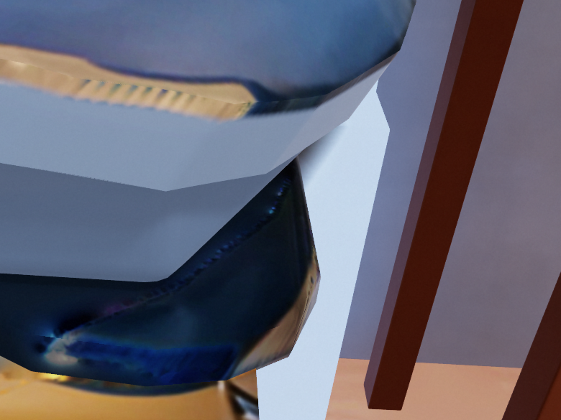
What is the distance between the camera and the point at (242, 400)? (Unit: cm)
44.3
Find the depth of the point at (329, 105). (Unit: cm)
42.8
what is distance of the point at (357, 33) to the camera
(Unit: cm)
44.3
Estimate depth: the point at (106, 174). (Unit: cm)
37.7
Need depth of the point at (139, 38) from the camera. (Unit: cm)
36.4
Are the camera and the point at (77, 363) separated by more than 100 centimetres?
Nope.
Find the distance between the point at (217, 369) and the camera. (Unit: cm)
44.6
